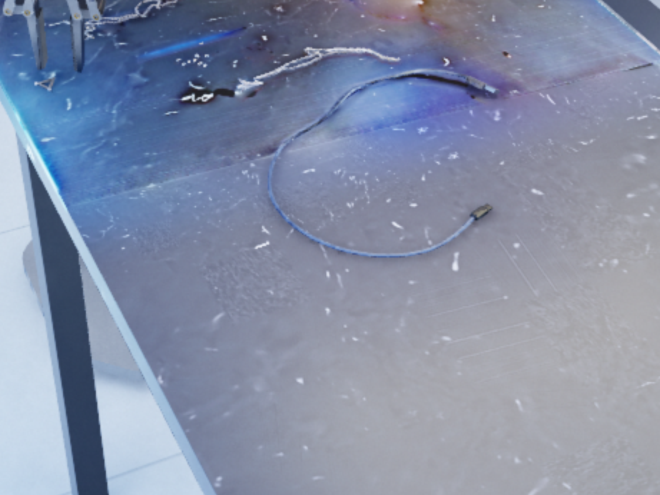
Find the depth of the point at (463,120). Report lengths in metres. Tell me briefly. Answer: 1.37 m from the camera.
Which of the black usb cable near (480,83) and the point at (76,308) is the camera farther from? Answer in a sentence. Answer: That would be the point at (76,308).
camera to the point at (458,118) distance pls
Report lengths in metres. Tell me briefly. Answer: Around 1.37 m.
